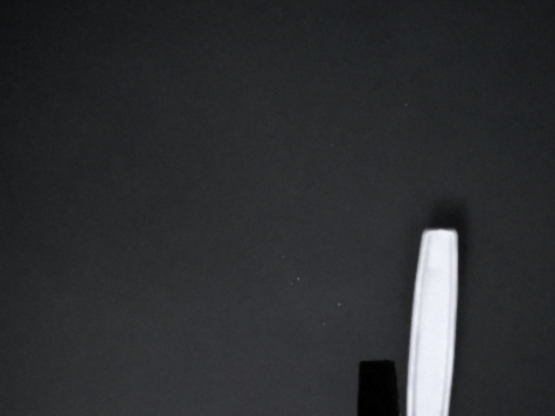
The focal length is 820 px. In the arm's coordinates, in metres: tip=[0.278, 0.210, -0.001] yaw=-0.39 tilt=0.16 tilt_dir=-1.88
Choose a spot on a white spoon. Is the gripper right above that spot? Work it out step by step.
White spoon: at (435, 333)
Where the gripper would land: (457, 277)
Offset right in the picture ≈ -0.006 m
Offset up in the picture ≈ -0.018 m
Picture right, in the arm's axes = (cos(yaw), sin(yaw)) = (cos(-0.39), sin(-0.39)) = (0.925, -0.380)
Picture up, in the arm's axes = (-sin(yaw), cos(yaw)) = (0.380, 0.925)
Move = offset right * picture right + offset up * picture up = -0.006 * (0.925, -0.380) + (-0.018) * (0.380, 0.925) = (-0.012, -0.014) m
Goal = tip + move = (0.278, 0.210) + (-0.012, -0.014) = (0.266, 0.196) m
Distance to move = sqrt((-0.012)^2 + (-0.014)^2) = 0.018 m
Lined up (within 0.02 m)? 0.018 < 0.02, so yes
